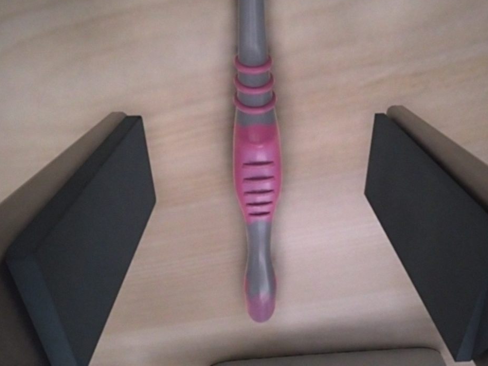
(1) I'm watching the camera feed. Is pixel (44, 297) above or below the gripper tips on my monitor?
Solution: Pixel (44, 297) appears below the gripper tips in the photo.
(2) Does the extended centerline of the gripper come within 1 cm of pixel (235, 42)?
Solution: No.
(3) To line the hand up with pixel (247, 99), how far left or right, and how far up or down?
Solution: 0.2 cm to the left and 1.1 cm up.
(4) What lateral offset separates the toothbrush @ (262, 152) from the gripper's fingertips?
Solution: Approximately 0.1 cm to the right.
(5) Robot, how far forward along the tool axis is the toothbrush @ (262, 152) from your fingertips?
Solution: Around 0.7 cm to go.
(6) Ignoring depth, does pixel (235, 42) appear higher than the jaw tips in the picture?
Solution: Yes.
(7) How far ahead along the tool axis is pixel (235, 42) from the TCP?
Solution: 1.3 cm forward.
